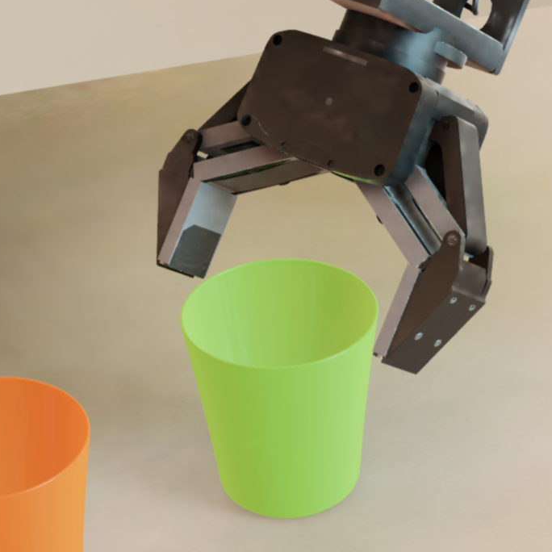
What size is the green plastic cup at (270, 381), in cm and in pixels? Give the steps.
Actual size ≈ 10.5 cm
Endpoints: (255, 513), (285, 258)
Size in the image = √((285 - 255)² + (513 - 258)²) = 257 px
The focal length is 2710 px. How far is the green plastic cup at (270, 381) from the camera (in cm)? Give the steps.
Distance from the camera = focal length × actual size / size in the image = 2710 × 10.5 / 257 = 110.7 cm
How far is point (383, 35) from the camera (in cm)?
105.1
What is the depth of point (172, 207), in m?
1.103
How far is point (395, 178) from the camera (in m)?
1.034
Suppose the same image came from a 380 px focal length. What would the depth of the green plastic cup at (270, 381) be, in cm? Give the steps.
Distance from the camera = focal length × actual size / size in the image = 380 × 10.5 / 257 = 15.5 cm
